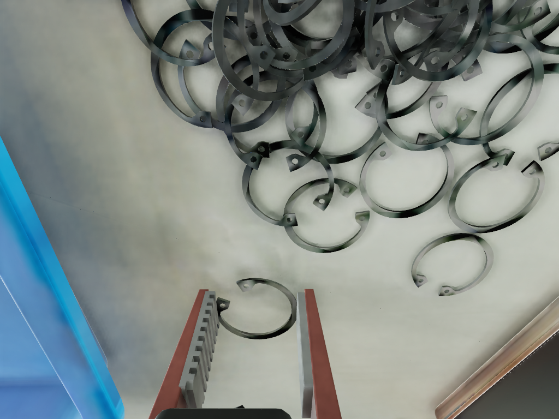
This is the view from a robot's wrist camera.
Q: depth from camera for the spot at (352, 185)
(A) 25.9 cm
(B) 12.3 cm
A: (B)
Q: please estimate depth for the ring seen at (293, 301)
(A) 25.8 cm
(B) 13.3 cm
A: (B)
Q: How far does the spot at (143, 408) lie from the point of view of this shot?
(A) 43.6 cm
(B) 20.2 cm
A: (B)
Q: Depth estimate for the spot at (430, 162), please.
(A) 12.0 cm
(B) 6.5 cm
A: (A)
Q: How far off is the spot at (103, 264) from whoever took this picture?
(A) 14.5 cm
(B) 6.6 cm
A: (A)
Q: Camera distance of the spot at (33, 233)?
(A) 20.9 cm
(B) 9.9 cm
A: (B)
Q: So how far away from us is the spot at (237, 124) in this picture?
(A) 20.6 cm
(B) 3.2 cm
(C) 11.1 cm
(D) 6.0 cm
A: (C)
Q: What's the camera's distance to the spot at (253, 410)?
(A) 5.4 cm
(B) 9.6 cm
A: (A)
